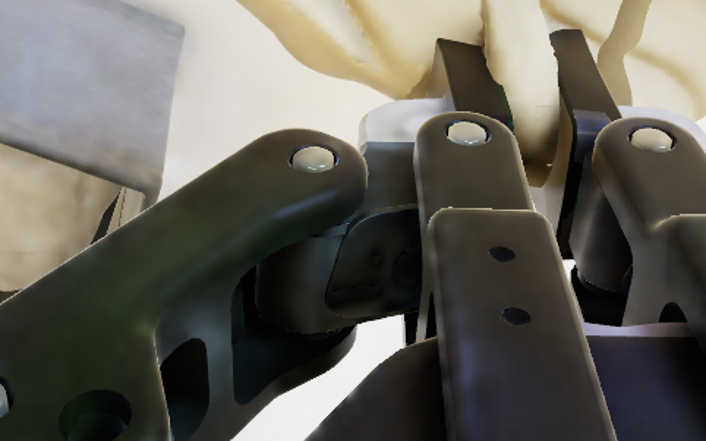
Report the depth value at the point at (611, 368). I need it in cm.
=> 9.6cm.
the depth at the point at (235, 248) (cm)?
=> 10.6cm.
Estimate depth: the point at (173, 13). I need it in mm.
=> 465mm.
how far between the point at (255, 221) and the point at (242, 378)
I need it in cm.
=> 2.2cm.
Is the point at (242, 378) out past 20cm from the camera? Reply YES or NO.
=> NO.
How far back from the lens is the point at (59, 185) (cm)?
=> 46.3cm.
